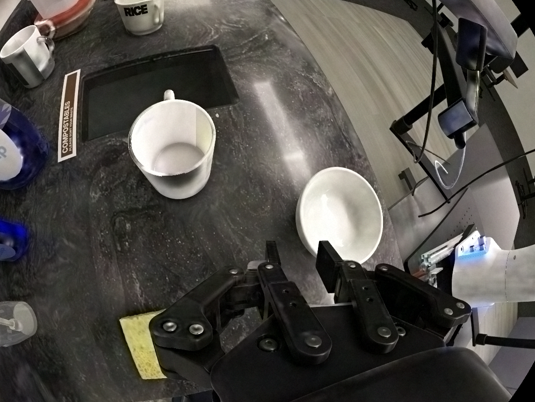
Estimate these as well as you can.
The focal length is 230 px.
is the gripper right of the white patterned mug at x=133, y=6
Answer yes or no.
yes
How far is the fingertip position from the dish soap bottle at x=6, y=154?
33.1 cm
What is the distance between the camera and the white bowl at x=344, y=221?
28.8 cm
Quick one: is the white bowl at x=344, y=221 leftward of the tool tip? Answer yes or no.
no
depth from camera for the white patterned mug at x=133, y=6
26.6 cm
Should the hand be moved left or right to match up with the white mug at x=176, y=139?
left
What forward distance along the gripper's axis separates the fingertips from the white mug at x=176, y=139?
13.2 cm
